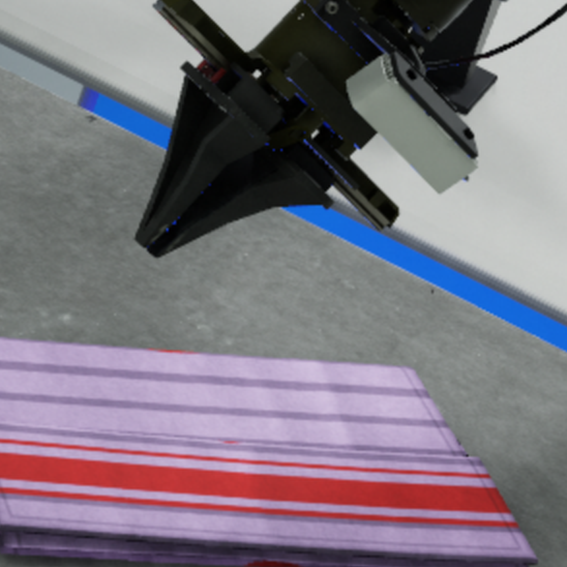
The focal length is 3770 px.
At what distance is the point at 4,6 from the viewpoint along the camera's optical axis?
2.218 metres

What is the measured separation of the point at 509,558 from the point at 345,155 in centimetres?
27.0

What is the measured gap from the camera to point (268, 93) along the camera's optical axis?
169.6cm

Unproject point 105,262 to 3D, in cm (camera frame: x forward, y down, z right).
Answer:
(201.3, -1.1, -9.5)

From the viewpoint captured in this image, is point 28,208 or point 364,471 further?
point 28,208

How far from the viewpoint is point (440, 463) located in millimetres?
1922

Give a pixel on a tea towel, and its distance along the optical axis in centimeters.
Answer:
(33,405), 184.8 centimeters

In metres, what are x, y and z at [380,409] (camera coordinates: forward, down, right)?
(1.953, 0.065, 0.050)

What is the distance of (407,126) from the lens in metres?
1.653

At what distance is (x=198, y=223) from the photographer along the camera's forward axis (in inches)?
67.59

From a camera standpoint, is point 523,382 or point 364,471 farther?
point 523,382

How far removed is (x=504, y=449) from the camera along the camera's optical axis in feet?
6.517

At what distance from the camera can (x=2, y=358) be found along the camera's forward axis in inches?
73.73

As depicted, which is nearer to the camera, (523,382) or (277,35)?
(277,35)

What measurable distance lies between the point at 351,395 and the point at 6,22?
0.384 metres

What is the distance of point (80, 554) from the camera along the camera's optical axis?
1.773 metres

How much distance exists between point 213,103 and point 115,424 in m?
0.203

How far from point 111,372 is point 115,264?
132 millimetres
